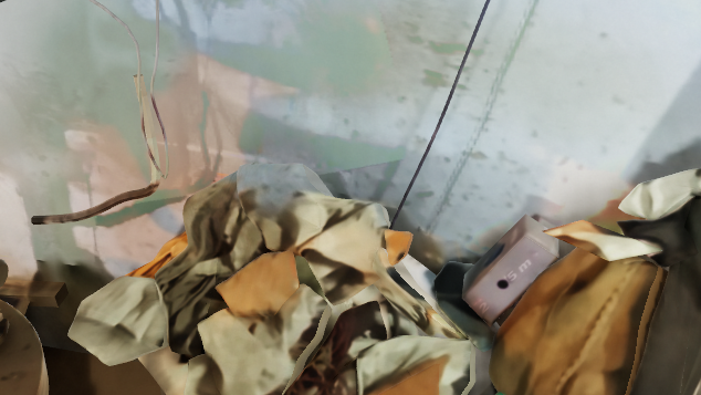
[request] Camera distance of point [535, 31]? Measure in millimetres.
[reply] Approx. 1088 millimetres
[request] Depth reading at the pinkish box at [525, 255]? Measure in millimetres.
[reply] Approx. 1152 millimetres
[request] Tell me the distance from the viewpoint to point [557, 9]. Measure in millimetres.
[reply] Approx. 1067 millimetres
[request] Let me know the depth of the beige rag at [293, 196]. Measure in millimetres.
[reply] Approx. 1106 millimetres
